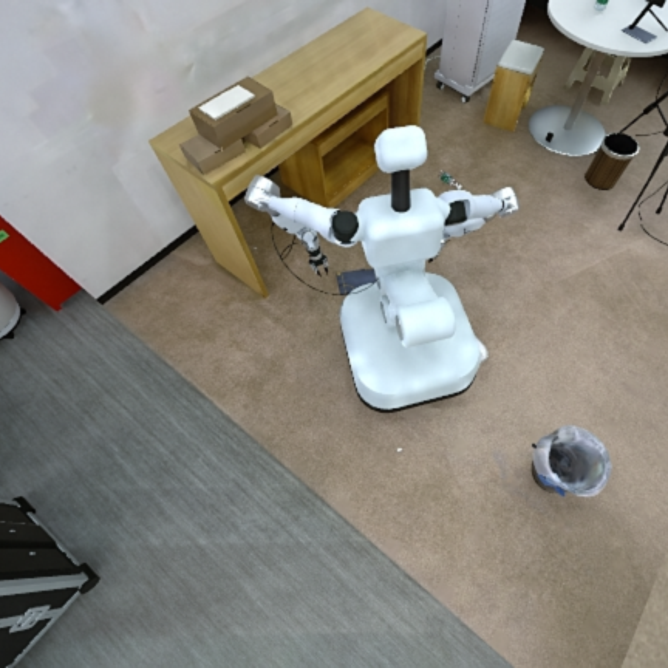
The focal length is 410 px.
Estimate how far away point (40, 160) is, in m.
1.618
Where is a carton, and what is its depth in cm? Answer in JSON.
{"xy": [220, 138], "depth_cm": 151.2}
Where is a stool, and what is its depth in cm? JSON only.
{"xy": [509, 92], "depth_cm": 271.8}
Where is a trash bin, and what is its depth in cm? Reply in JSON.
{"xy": [586, 458], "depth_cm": 172.4}
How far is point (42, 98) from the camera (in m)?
1.516
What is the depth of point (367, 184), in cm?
265.5
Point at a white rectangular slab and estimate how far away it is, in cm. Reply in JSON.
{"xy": [226, 105], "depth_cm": 150.4}
